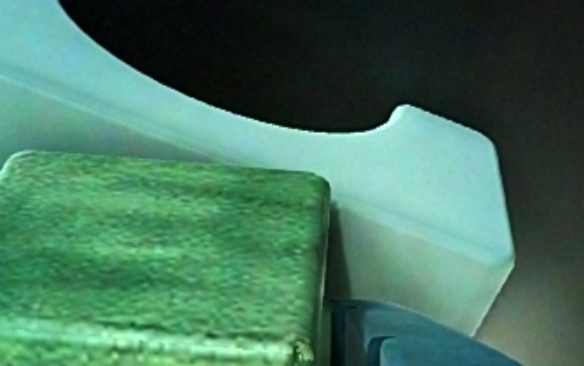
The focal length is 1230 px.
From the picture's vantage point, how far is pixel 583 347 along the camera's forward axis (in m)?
0.152

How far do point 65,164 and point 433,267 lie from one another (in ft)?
0.114

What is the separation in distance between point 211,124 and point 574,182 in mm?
48

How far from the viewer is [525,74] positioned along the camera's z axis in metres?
0.136

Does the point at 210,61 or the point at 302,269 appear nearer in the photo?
the point at 302,269

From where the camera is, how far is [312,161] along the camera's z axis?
116mm

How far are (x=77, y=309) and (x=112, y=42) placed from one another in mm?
57

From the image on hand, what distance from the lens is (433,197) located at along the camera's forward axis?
0.119 meters

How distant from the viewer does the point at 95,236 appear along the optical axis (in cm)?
9.6

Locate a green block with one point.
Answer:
(182, 304)

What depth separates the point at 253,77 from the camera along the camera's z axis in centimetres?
13.8

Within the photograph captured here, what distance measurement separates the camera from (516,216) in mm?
144

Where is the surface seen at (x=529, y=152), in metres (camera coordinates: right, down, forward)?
(0.027, -0.003, 0.140)

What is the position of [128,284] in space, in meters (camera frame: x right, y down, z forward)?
(-0.012, 0.007, 0.090)

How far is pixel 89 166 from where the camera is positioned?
0.350 feet
